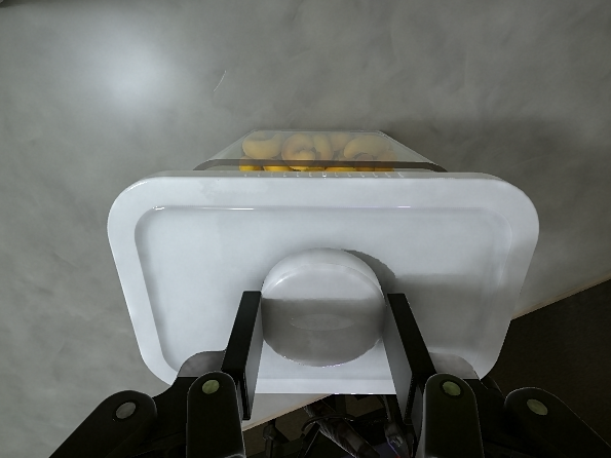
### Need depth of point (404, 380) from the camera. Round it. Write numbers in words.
ten centimetres

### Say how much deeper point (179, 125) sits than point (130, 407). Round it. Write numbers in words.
twenty-four centimetres

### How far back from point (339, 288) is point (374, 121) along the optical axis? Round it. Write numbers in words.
twenty centimetres

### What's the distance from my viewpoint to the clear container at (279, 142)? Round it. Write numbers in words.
twenty-four centimetres

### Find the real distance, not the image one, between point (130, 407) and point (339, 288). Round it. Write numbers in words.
seven centimetres

